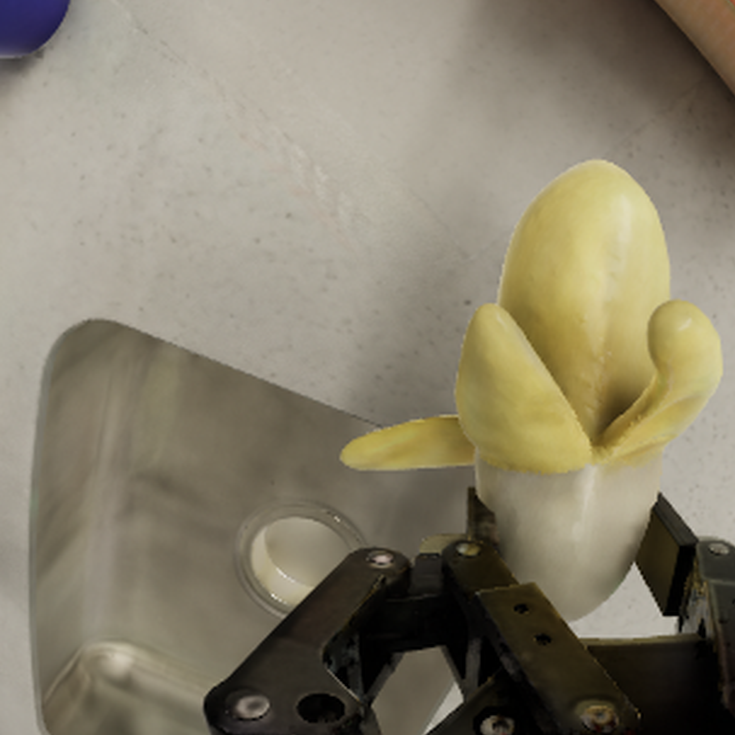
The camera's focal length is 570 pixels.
Based on this photo, what's the distance between the surface at x=88, y=88 and the surface at x=52, y=352, in inches? -> 5.3 inches
What depth does the camera see the surface at x=673, y=323 at, in inches? -> 3.5 inches
How far away does the surface at x=721, y=401 sit from the point where this was shot, in inches? -> 8.9 inches
How far off is the surface at x=88, y=88 from whoever took this picture, in inches? -> 9.4 inches
Relative to the camera, is the surface at x=306, y=311 farther off than the surface at x=593, y=258? Return a boolean. -> true
What distance separates the surface at x=263, y=61 from the camera, in inches? -> 8.9 inches
The surface at x=52, y=352 is how far from the camera, in inches? -> 10.7 inches
How far apart are the surface at x=263, y=61 and the surface at x=673, y=323 in real space, point to point, in inches? -> 8.4 inches
